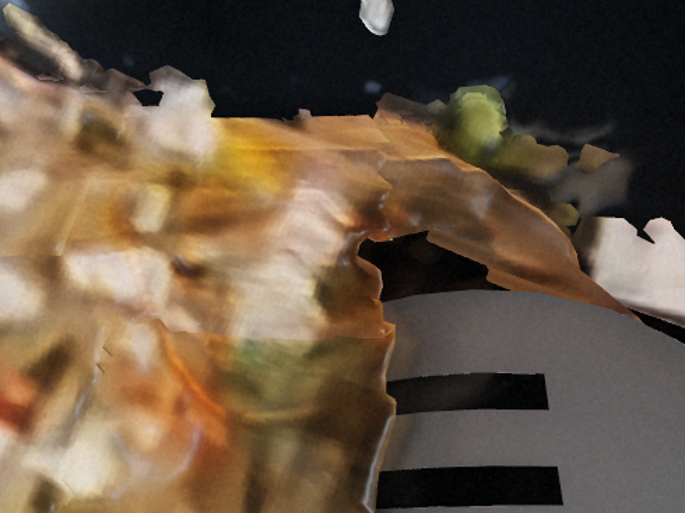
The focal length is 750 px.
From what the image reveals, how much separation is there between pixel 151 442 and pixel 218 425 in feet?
0.038

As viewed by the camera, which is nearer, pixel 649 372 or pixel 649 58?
pixel 649 372

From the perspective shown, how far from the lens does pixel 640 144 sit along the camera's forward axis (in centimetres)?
14.2

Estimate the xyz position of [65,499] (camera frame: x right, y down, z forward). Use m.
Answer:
(-0.047, 0.041, 0.126)

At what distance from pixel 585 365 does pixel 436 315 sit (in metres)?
0.025

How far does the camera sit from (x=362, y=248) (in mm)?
154

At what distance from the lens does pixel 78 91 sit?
0.495ft

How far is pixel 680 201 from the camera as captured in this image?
140mm

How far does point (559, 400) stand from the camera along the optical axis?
4.21 inches

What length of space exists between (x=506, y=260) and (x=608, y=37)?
5.0 centimetres

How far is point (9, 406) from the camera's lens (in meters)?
0.132

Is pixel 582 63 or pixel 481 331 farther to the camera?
pixel 582 63

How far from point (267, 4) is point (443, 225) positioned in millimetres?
61

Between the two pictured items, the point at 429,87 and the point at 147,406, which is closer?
the point at 147,406

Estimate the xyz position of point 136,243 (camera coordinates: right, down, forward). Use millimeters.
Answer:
(-38, -2, 136)

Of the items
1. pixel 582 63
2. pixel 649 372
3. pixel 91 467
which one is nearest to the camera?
pixel 649 372

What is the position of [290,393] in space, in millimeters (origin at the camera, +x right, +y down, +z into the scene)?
(-9, 24, 130)

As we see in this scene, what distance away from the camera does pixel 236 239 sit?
14.0 cm

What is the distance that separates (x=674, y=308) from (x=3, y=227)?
120 mm

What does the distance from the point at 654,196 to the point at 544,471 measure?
2.17 inches

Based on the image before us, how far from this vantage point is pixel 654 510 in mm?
97

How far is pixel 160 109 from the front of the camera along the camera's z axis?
154mm

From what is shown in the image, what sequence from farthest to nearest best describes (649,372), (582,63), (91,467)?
1. (582,63)
2. (91,467)
3. (649,372)
